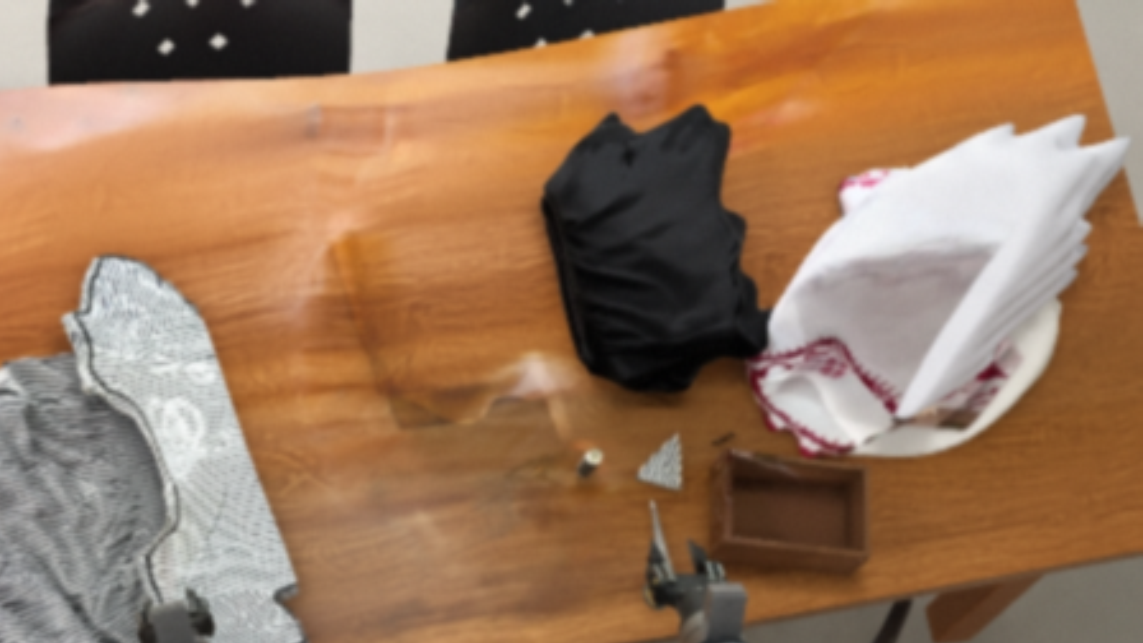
- the wooden box at pixel (x=781, y=493) tip-to-tip length: 0.2 m.
- d(the wooden box at pixel (x=781, y=493), the white cloth at pixel (x=986, y=241)): 0.4 m.
- depth to the white cloth at pixel (x=986, y=241): 3.4 m.
